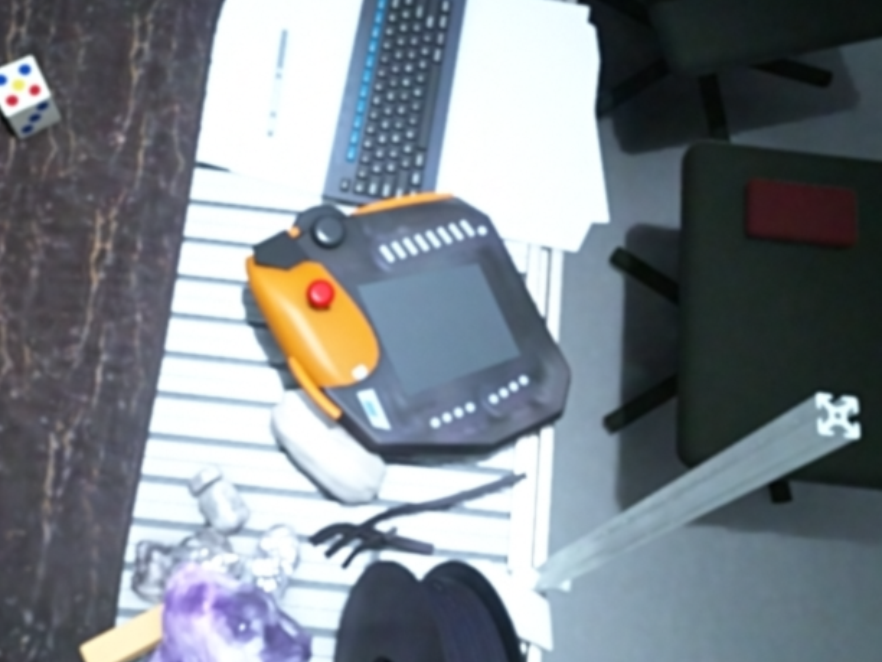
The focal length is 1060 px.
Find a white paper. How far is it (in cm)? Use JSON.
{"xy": [529, 183], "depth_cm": 120.5}
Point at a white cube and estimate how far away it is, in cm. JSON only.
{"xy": [25, 97], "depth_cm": 114.6}
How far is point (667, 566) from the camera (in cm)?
184.3
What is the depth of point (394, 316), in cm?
106.6
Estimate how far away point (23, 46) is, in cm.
122.7
